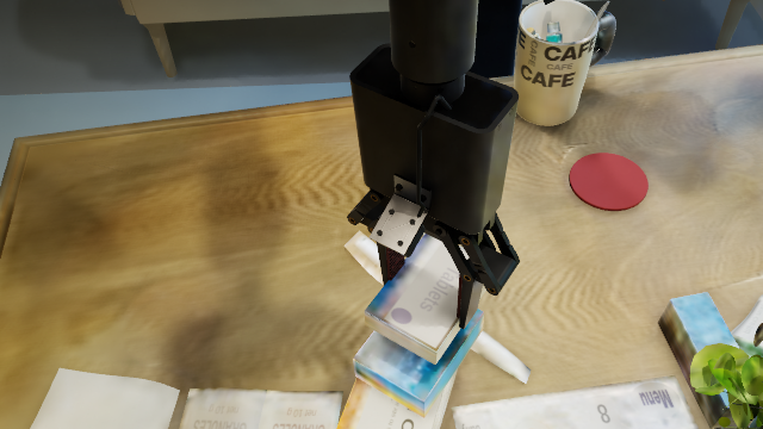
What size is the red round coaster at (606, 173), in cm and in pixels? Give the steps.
Physical size ≈ 9.0 cm
Opposite edges: (568, 181), (648, 181)
Size in the image = 648 − 568 = 80 px
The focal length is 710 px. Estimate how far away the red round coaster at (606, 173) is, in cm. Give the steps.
Depth = focal length × physical size / size in the image = 710 × 9.0 / 80 = 79.9 cm
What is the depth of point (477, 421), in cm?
64.5
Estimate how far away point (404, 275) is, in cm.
58.8
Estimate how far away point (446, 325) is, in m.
0.557
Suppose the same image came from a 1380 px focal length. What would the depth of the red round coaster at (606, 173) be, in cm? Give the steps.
Depth = focal length × physical size / size in the image = 1380 × 9.0 / 80 = 155.2 cm
